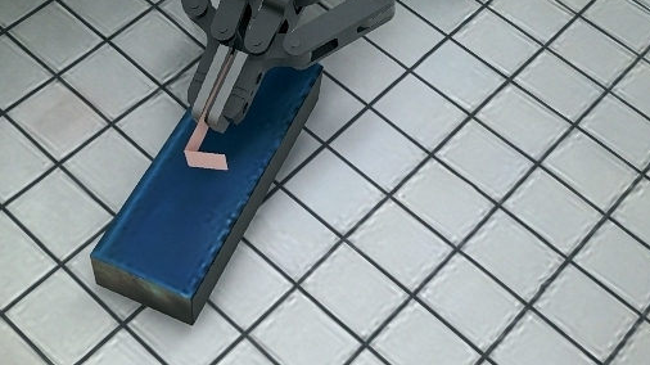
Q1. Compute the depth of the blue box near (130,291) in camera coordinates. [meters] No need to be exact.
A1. 0.47 meters.

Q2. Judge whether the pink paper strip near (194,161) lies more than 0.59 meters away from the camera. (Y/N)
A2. N.

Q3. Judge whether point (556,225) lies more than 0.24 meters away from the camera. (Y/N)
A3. Y.

